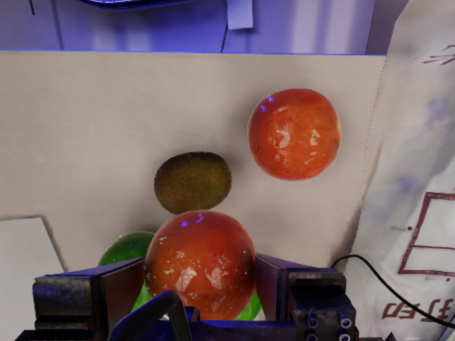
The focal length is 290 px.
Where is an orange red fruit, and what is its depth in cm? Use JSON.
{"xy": [294, 134], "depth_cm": 20.8}
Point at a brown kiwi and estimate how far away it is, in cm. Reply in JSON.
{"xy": [199, 172], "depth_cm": 24.6}
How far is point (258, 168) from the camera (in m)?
0.298
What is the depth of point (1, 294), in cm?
36.0
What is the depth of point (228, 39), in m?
0.927
